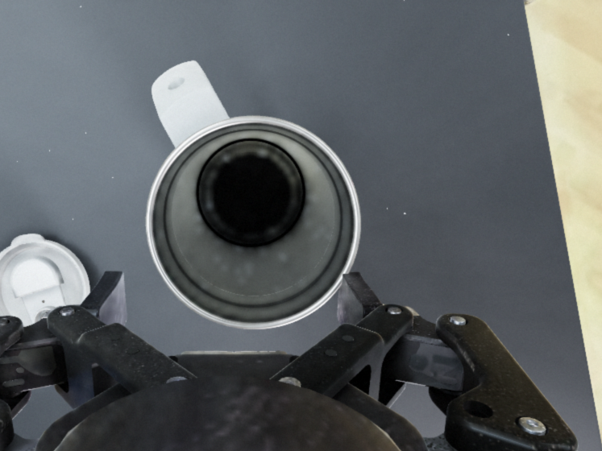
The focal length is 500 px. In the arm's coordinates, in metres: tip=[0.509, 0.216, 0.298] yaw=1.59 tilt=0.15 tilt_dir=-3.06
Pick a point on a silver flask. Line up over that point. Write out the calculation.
Silver flask: at (259, 247)
Going straight down, the gripper lands at: (240, 223)
Offset right in the image ≈ 0.017 m
Offset up in the image ≈ -0.019 m
Image right, in the arm's axes = (cos(yaw), sin(yaw)) = (cos(1.59), sin(1.59)) = (-0.019, 1.000)
Image up, in the arm's axes = (-sin(yaw), cos(yaw)) = (-1.000, -0.019)
Move = offset right * image right + offset up * image up = 0.017 * (-0.019, 1.000) + (-0.019) * (-1.000, -0.019) = (0.019, 0.017) m
New position = tip + move = (0.509, 0.216) + (0.019, 0.017) = (0.528, 0.233) m
Distance to move = sqrt(0.019^2 + 0.017^2) = 0.025 m
Lined up before moving (within 0.02 m)? 0.025 >= 0.02, so no
